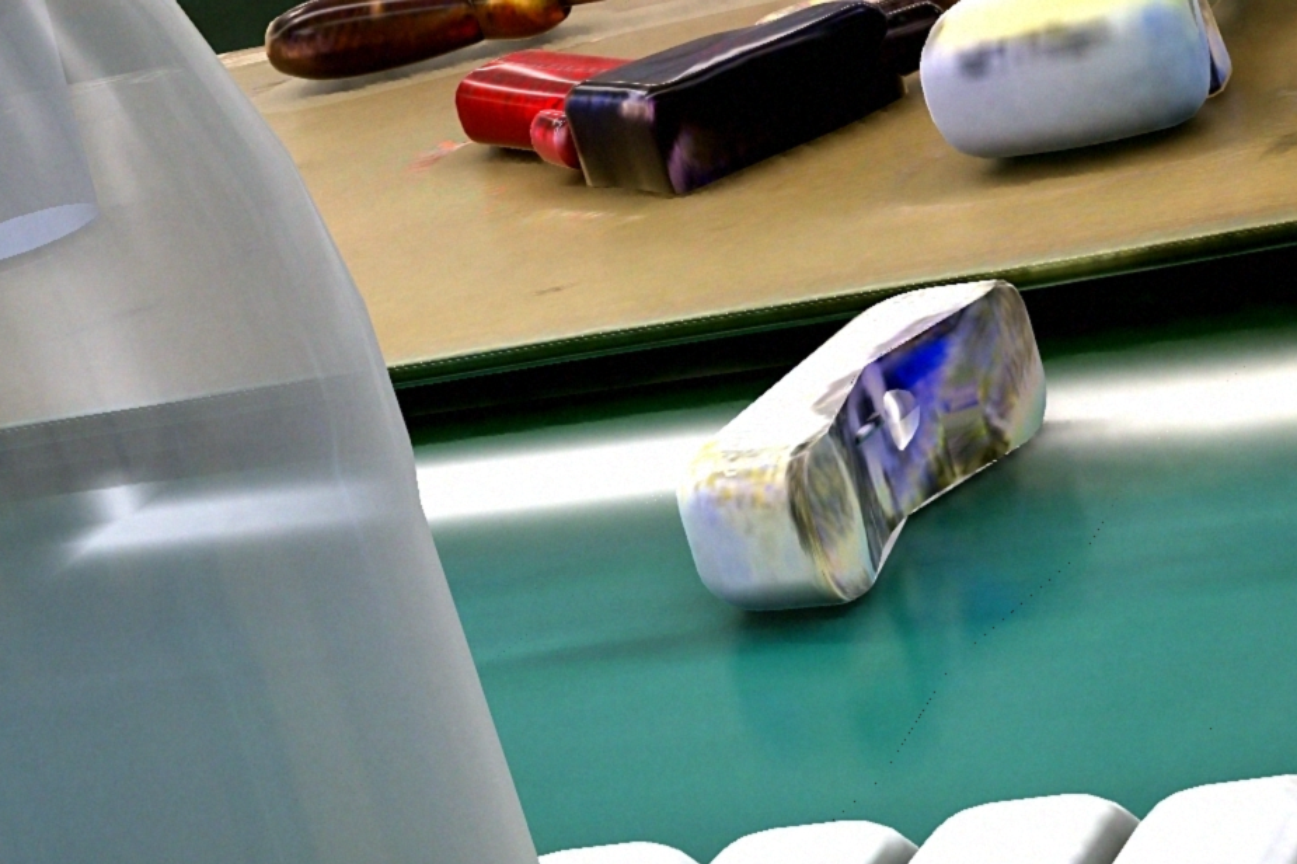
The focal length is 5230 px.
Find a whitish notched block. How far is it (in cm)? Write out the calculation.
Location: (868, 462)
Endpoints: (799, 364), (919, 507)
Span in pixels = √((919 - 799)² + (507 - 364)²) = 187 px
Real span ≈ 3.2 cm
Depth = focal length · real span / span in pixels = 5230 · 3.2 / 187 = 89.5 cm
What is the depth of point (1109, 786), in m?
0.752
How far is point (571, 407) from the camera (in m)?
1.017
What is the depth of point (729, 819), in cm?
78.3
